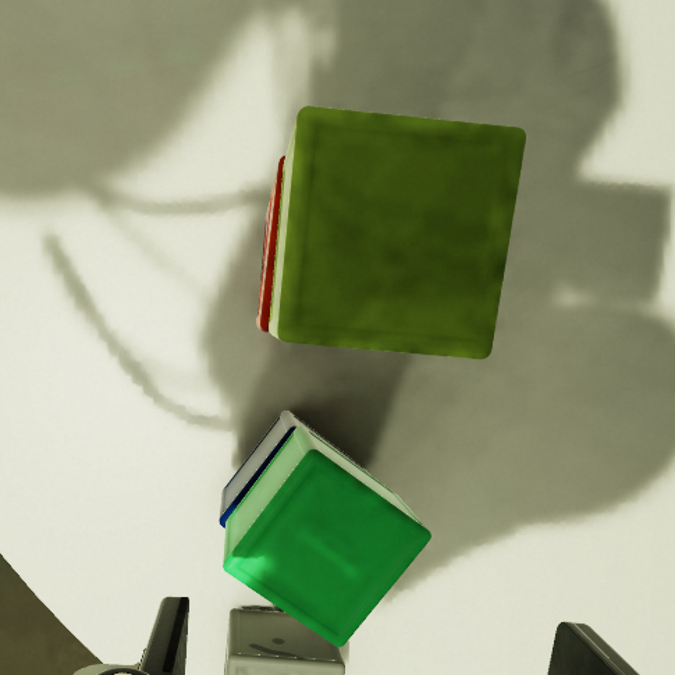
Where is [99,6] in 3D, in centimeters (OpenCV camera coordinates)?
(-10.4, -13.7, 30.6)

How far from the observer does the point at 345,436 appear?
0.326m

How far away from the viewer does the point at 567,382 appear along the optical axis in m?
0.341

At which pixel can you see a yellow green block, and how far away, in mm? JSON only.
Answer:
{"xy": [440, 194], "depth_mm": 167}

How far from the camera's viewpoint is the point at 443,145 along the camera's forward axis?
16.7 centimetres

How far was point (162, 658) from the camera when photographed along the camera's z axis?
11.1 cm

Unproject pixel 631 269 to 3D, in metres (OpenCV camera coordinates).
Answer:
(0.134, -0.026, 0.344)

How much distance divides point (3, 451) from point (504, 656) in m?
0.278

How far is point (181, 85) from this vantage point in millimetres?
312

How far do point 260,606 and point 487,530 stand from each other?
122 mm

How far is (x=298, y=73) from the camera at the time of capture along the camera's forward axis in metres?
0.319

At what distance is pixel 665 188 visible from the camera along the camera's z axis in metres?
0.345

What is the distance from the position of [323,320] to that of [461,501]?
0.667 feet

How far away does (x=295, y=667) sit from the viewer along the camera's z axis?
10.66 inches

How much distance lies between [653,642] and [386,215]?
0.309 meters
